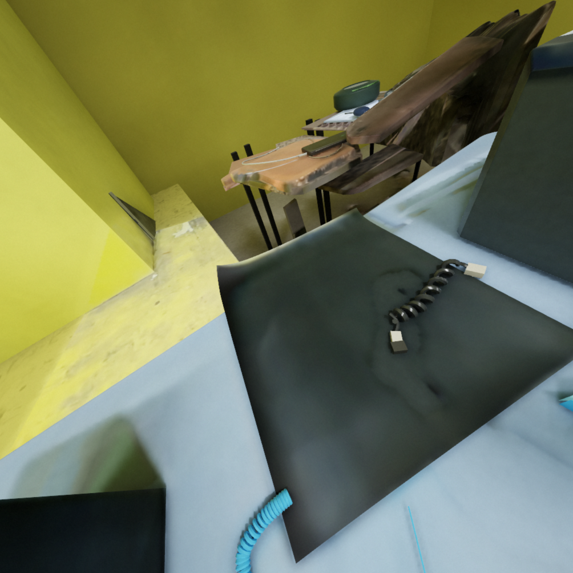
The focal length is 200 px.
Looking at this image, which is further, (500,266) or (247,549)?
(500,266)

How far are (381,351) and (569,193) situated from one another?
0.20 metres

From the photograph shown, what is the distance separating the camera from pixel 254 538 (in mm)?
134

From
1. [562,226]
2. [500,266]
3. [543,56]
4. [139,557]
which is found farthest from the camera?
[500,266]

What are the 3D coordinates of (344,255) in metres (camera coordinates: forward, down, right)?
(0.302, -0.044, 0.085)

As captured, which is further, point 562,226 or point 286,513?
point 562,226

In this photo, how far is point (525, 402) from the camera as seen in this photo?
15.1 cm

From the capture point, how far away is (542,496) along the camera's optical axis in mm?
121

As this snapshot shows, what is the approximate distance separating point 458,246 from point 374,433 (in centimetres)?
24.9

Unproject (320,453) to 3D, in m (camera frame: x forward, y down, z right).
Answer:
(0.157, 0.131, 0.026)

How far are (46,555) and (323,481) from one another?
151 mm

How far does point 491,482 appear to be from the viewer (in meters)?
0.13

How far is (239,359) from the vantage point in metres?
0.23

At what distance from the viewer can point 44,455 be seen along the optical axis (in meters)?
0.21

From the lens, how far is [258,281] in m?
0.30

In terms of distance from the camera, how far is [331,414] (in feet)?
0.57

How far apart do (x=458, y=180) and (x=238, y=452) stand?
512 mm

